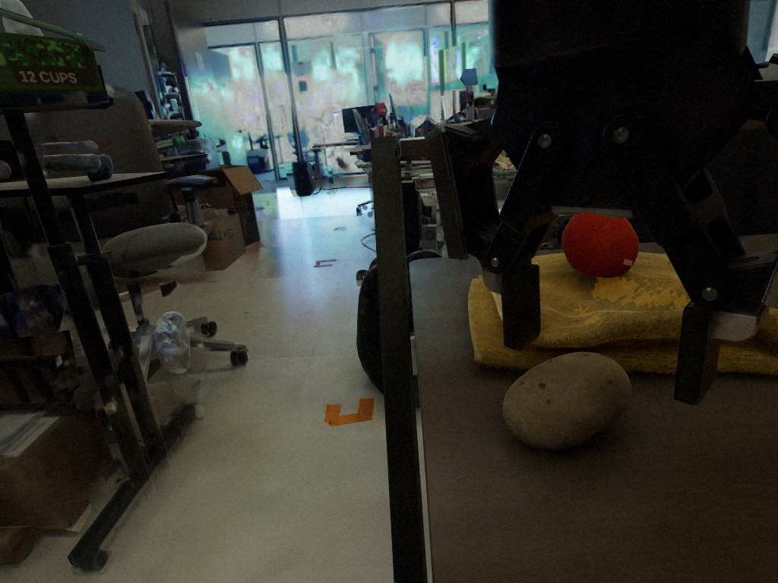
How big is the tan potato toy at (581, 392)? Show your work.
True size ≈ 5.9 cm
Edge pixels: (510, 430), (624, 370)
Size in the image = √((624 − 510)² + (430 − 370)²) = 129 px
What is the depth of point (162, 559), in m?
0.960
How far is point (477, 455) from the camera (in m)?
0.199
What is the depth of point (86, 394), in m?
1.634
